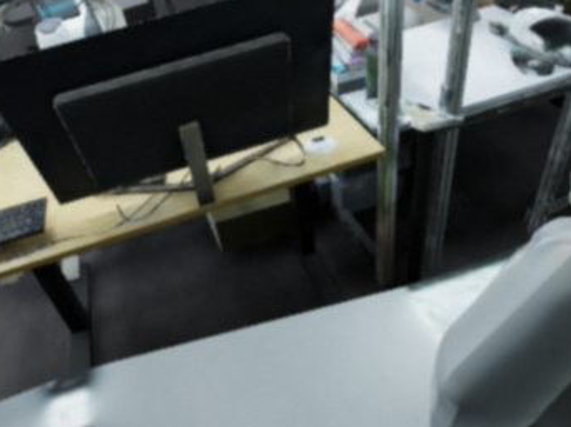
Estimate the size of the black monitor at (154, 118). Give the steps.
Actual span ≈ 72.1 cm
Endpoints: (27, 153), (330, 70)
Span in the image = √((330 - 27)² + (153 - 70)²) = 314 px
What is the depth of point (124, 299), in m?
1.953
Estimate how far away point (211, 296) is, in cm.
188.5
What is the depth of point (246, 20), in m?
0.950
